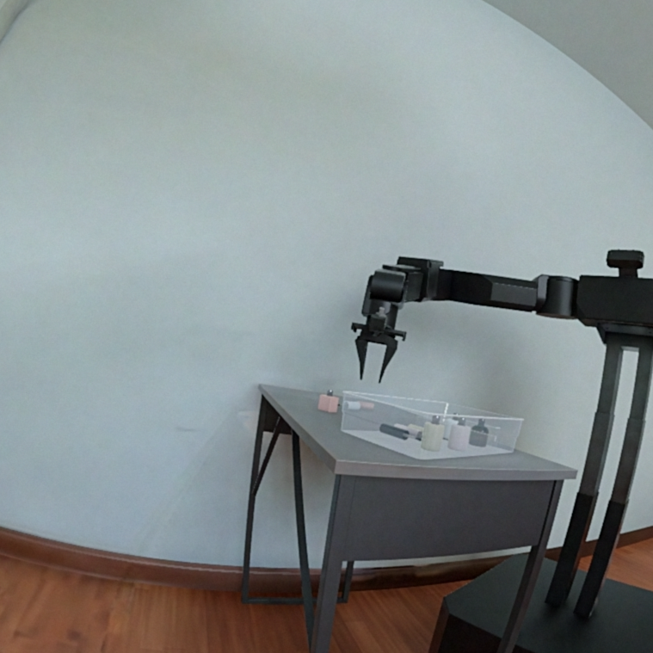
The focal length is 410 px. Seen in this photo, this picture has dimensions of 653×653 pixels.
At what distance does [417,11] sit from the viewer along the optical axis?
1.446 metres

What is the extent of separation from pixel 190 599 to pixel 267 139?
1.512 m

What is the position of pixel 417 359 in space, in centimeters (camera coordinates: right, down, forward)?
(31.7, 11.3, 139.4)

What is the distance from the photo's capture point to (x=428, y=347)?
140.6cm

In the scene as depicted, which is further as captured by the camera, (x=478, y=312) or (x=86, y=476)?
(x=478, y=312)

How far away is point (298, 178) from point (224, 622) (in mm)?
1416

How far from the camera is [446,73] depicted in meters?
1.470

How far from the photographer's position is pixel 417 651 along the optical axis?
0.932 meters

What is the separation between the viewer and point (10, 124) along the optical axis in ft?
3.371

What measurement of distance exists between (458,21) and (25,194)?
74.86 inches

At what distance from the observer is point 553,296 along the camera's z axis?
92.5 centimetres

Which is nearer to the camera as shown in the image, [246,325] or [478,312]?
[246,325]

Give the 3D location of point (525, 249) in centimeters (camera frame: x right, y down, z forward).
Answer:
(81.2, -33.6, 154.2)

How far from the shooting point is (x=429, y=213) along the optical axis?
56.03 inches

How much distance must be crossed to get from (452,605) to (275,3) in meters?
2.124

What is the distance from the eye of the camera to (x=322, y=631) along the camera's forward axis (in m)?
0.419

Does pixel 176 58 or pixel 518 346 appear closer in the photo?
pixel 176 58
